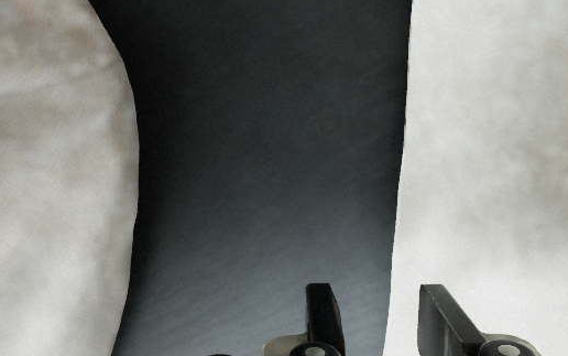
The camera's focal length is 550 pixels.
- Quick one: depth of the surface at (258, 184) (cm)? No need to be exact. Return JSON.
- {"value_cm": 22}
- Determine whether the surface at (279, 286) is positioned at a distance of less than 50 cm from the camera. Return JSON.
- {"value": true}
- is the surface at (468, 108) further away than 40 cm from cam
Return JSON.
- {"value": false}
